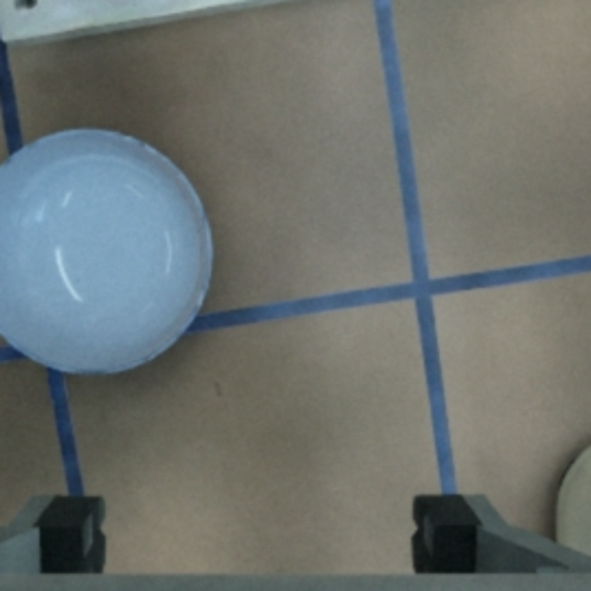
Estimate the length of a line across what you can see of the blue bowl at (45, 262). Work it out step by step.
True size ~ 13.5 cm
Edge pixels: (90, 129), (90, 373)
Apparent size = 373 - 129 = 244 px
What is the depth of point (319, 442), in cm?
42.2
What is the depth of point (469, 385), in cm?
41.9
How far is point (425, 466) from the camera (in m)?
0.42
